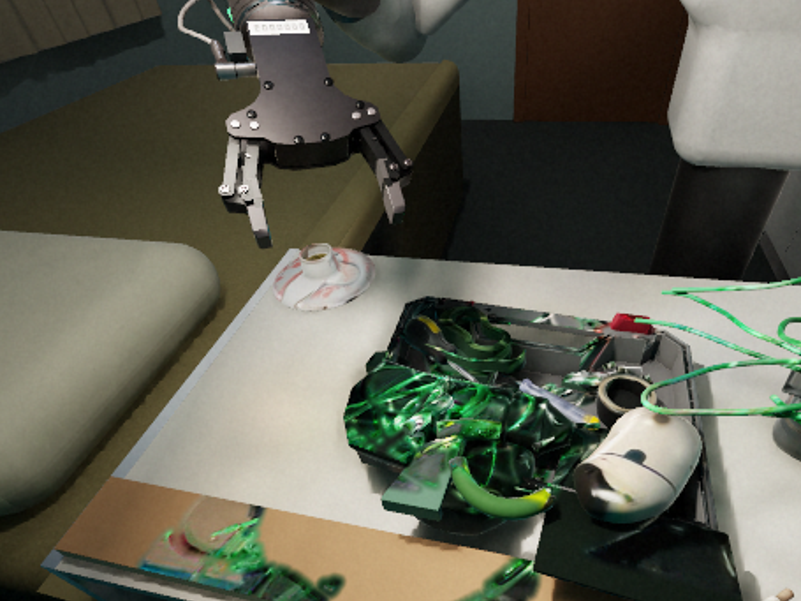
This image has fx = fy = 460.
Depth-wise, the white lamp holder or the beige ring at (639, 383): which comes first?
The beige ring
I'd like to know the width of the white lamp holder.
13.3 cm
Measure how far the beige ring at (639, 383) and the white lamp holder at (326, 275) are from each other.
39.7 cm
